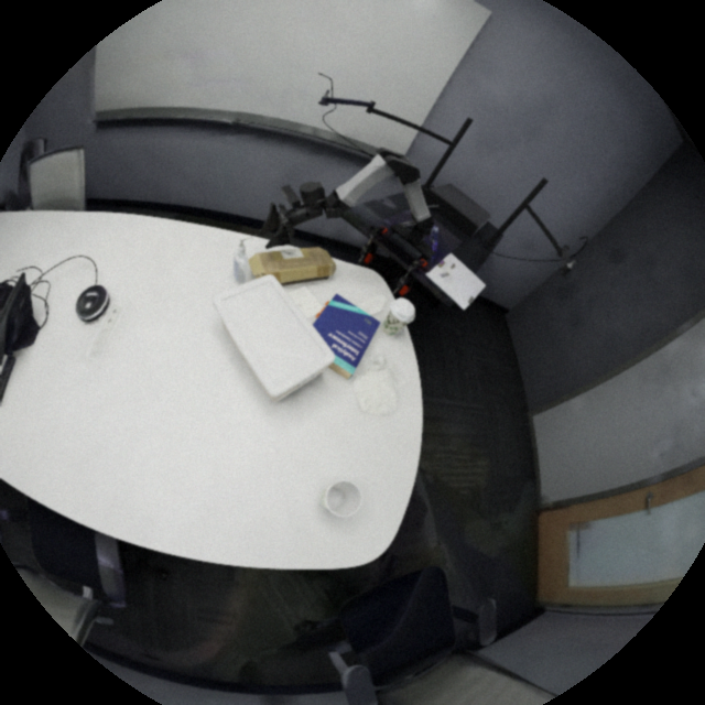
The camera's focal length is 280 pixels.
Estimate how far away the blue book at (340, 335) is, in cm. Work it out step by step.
Actual span ≈ 18.1 cm
Opposite edges: (316, 320), (365, 351)
Span in the image = sqrt((365 - 316)^2 + (351 - 320)^2) = 58 px
Distance from the camera = focal length * actual span / span in the image = 280 * 18.1 / 58 = 87.4 cm
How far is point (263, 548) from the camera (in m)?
0.534
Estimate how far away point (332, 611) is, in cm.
97.7
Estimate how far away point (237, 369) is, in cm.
73.1
